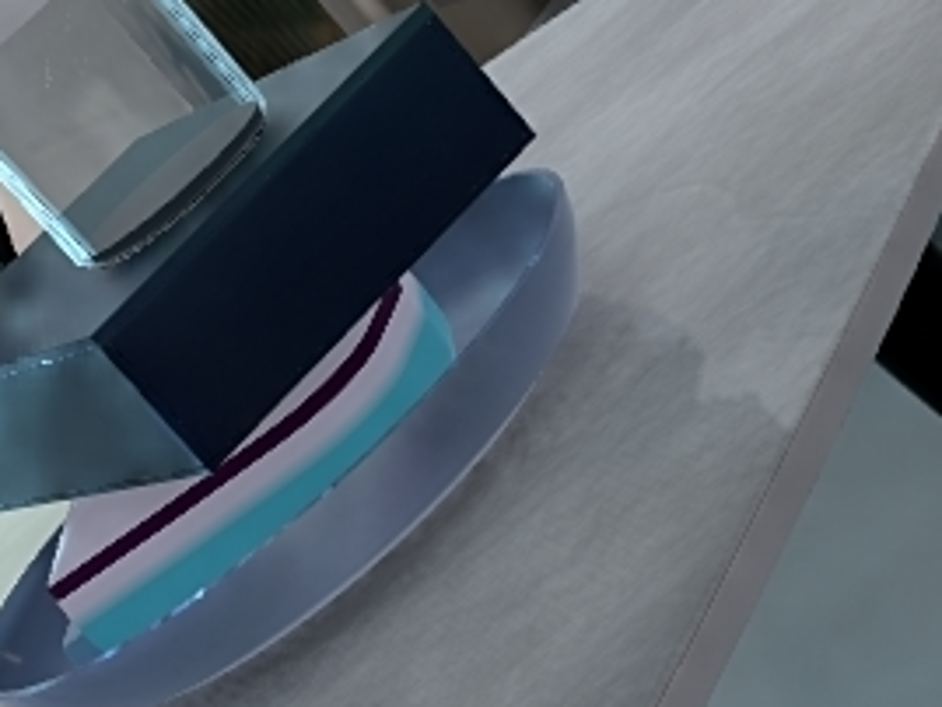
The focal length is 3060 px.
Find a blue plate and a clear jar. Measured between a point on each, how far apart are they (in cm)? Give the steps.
Blue plate: pixel (516, 302), depth ≈ 89.8 cm
Clear jar: pixel (68, 134), depth ≈ 92.6 cm
Difference across the image ≈ 14.2 cm
Depth difference = 92.6 - 89.8 = 2.8 cm
Distance = √(difference across the image² + depth difference²) = √(14.2² + 2.8²) = 14.5 cm
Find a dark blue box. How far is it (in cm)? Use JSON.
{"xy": [103, 390], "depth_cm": 91.7}
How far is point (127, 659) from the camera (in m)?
0.91
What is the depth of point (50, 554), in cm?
109.0
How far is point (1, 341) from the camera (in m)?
1.01
